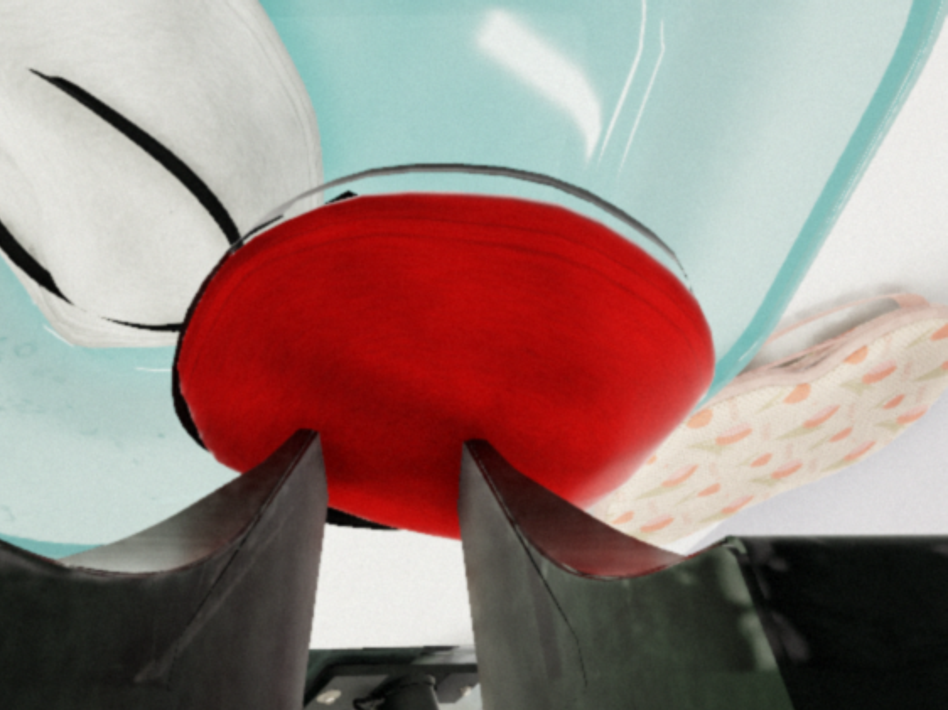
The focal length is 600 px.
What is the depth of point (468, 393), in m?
0.118
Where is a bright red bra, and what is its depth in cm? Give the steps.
Location: (365, 333)
Edges: (184, 317), (711, 382)
Apparent size = √((711 - 184)² + (382 - 317)²) = 531 px
Real size ≈ 10.6 cm
Distance from the camera = focal length × real size / apparent size = 600 × 10.6 / 531 = 12.0 cm
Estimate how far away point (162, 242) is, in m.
0.206
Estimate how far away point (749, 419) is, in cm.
44.2
